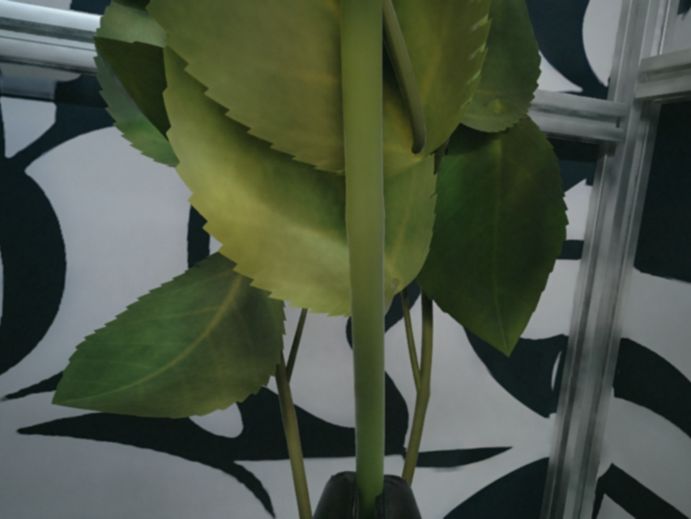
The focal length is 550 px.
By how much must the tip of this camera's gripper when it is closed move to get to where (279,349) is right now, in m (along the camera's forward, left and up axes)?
(0.047, 0.022, 0.020)

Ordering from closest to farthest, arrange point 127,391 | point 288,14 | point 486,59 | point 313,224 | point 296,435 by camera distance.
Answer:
point 288,14
point 313,224
point 127,391
point 486,59
point 296,435

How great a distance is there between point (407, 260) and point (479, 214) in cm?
5.7

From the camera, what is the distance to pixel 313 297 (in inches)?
3.57

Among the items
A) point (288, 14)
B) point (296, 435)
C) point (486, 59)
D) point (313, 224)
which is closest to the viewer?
point (288, 14)

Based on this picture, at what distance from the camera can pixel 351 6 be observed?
0.204 feet

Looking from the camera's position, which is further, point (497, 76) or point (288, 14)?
point (497, 76)

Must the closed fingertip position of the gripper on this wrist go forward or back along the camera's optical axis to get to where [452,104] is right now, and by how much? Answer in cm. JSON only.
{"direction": "back", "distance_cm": 2.8}

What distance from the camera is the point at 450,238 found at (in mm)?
152

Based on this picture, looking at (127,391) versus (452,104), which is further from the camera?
(127,391)

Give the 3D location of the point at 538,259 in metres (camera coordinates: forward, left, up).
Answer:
(0.166, -0.059, 0.000)

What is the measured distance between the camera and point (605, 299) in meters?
0.44

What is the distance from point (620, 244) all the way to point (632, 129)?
0.09 m

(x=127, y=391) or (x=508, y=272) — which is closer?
(x=127, y=391)

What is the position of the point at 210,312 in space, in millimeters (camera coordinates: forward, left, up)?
(159, 39, -15)

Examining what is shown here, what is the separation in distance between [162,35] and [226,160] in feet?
0.48

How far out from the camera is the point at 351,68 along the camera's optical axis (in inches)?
2.56

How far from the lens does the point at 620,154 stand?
16.74 inches

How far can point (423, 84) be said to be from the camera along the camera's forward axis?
72mm

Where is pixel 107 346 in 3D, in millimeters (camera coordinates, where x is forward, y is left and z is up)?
(144, 61, -22)

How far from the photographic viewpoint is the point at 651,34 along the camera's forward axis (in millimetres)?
410

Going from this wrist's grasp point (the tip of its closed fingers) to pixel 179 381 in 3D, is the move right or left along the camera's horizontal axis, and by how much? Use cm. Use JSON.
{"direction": "left", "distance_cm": 4.5}

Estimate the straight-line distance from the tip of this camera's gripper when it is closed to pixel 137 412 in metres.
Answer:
0.06

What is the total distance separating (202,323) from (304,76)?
0.334 ft

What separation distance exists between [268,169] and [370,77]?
0.03m

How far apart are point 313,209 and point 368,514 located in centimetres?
5.3

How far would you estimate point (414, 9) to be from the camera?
0.220 ft
